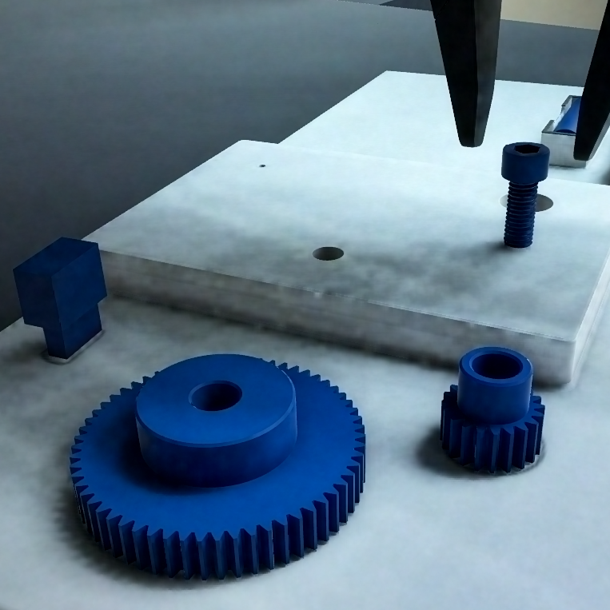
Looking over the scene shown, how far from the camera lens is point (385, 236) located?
267 millimetres

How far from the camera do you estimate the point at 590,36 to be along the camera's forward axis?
22.53 inches

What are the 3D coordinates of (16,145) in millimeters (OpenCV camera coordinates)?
(-136, -75, 417)

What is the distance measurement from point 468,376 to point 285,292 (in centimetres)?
7.0

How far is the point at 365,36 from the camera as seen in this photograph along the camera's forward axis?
1.950 feet

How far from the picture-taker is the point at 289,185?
1.004 ft

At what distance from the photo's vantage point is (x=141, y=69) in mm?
536

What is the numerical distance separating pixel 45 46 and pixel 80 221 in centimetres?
31.4

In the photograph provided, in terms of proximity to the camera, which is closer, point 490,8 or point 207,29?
point 490,8

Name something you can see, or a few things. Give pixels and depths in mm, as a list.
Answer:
- small blue bolt (524,164): 242 mm
- blue block (48,293): 226 mm

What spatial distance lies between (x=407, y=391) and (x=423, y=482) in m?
0.034

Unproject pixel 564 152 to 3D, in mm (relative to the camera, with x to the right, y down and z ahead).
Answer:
(102, -60, 349)

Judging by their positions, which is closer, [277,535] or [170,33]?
[277,535]

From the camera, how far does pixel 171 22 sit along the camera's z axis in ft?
2.152

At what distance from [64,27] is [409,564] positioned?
581 millimetres

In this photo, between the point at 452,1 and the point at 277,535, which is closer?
the point at 277,535

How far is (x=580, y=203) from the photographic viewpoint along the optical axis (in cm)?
28.4

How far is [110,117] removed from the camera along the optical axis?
452mm
